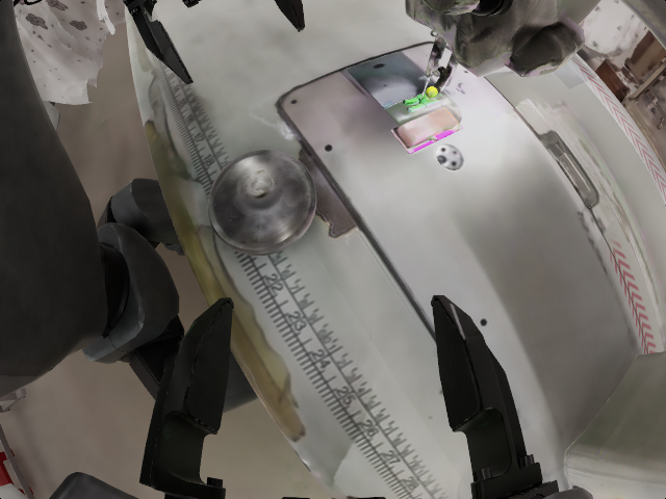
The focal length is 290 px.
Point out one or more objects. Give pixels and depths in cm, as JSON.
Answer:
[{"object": "shiny silver round disc", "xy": [272, 194], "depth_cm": 15.8}]

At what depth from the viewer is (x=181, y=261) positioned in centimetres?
97.8

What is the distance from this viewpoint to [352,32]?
0.22 metres

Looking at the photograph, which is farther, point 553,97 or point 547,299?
point 553,97

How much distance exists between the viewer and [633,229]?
16.8cm

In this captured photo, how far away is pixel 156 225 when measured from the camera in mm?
314

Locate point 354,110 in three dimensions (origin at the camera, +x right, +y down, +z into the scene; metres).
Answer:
(0.016, -0.101, 0.191)

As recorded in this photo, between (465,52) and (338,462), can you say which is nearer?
(465,52)

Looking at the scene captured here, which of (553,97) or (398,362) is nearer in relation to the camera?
(398,362)

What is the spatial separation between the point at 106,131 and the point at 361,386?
71.00 inches

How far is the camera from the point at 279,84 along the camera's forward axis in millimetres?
200

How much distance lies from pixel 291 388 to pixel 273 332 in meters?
0.03

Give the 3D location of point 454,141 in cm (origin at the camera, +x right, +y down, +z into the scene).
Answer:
(8.8, -7.8, 18.5)

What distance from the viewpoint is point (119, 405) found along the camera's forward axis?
83.3 centimetres

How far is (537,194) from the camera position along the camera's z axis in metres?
0.17

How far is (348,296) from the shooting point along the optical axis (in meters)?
0.16

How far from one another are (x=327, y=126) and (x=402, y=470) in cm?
23.2

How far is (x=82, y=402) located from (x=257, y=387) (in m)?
1.44
